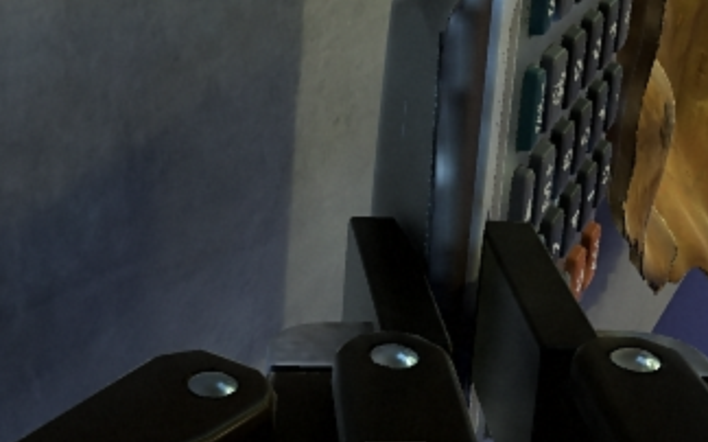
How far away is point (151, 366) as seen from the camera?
121mm

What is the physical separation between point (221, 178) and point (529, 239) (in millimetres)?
114

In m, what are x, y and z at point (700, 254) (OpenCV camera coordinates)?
(0.143, 0.014, 0.550)

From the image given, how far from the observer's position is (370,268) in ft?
0.496

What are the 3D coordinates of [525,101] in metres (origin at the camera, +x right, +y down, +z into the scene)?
(0.026, -0.019, 0.201)

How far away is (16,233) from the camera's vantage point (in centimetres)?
20.7

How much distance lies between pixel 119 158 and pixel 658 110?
0.803 feet

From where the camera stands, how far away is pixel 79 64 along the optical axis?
21.1 centimetres

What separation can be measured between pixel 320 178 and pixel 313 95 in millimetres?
24

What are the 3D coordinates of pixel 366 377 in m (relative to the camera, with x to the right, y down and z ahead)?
(0.001, 0.015, 0.122)

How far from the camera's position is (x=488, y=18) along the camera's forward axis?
0.139 metres

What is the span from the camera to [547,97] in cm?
21.0

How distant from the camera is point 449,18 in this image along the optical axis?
13.9cm

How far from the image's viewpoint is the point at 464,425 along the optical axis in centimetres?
11.5

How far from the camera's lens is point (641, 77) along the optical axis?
36.4 centimetres
